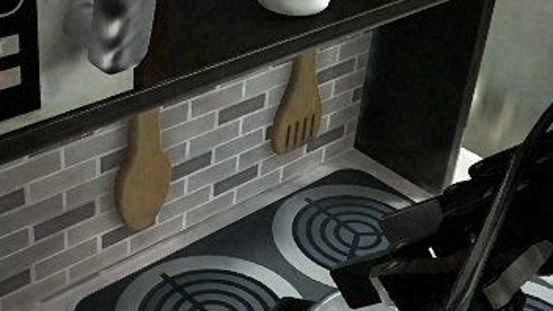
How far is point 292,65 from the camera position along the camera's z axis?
1.964 ft

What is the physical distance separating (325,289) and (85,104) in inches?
11.05

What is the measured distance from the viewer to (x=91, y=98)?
32.3cm

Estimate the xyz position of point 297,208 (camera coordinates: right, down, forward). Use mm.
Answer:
(15, 37, 633)

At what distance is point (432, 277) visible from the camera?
1.090 ft

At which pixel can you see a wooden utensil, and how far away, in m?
(142,173), 0.530 m

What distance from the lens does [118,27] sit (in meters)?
0.279

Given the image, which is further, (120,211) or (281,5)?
(120,211)

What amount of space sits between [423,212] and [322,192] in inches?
8.88

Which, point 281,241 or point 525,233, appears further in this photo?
point 281,241

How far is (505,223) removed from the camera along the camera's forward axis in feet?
1.136

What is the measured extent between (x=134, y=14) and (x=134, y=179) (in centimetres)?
25.8

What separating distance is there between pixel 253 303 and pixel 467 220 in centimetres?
21.6

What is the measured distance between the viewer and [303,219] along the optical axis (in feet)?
2.043

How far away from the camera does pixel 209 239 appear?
1.950 ft

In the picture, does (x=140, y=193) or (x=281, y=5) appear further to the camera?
(x=140, y=193)

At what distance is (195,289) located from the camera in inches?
21.74

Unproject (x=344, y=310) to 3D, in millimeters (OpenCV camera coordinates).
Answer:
(36, 83, 479)
